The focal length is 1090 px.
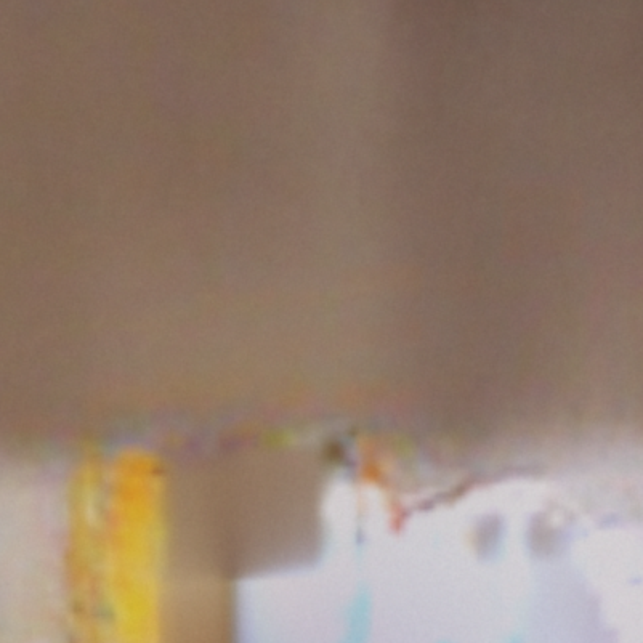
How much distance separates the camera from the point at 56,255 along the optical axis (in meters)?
0.25

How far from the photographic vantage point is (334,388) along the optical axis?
0.27 m

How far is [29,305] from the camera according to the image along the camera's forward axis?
25.4 cm

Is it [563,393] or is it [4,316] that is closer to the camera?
[4,316]

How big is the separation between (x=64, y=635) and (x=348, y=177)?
13.2cm

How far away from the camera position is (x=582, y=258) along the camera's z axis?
10.64 inches

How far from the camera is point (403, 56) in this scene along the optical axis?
0.26m

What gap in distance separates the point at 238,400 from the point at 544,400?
78mm

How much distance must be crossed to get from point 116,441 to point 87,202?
5.7 cm

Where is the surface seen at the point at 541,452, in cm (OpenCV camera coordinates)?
(5.6, 3.4, 27.6)

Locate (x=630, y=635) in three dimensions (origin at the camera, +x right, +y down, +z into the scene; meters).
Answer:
(0.084, 0.085, 0.288)

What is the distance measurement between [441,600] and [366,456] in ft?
0.15

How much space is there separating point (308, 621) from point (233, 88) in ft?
0.43

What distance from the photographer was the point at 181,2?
0.25m

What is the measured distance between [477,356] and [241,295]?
0.06 metres

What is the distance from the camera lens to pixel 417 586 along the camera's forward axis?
27.7cm

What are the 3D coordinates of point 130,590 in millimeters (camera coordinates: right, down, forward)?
(-47, 66, 267)

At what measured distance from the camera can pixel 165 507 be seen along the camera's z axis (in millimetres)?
265

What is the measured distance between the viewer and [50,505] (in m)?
0.26
